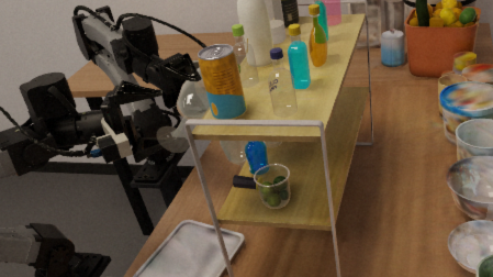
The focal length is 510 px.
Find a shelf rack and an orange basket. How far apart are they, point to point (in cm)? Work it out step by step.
Shelf rack: pixel (335, 129), depth ≈ 107.9 cm
Orange basket: pixel (435, 57), depth ≈ 152.1 cm
Offset across the image ≈ 41.5 cm
Depth offset = 152.1 − 107.9 = 44.2 cm
Distance = √(offset across the image² + depth offset²) = √(41.5² + 44.2²) = 60.6 cm
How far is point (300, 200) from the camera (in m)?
0.904
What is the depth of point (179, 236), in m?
1.116
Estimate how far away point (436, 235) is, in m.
1.033
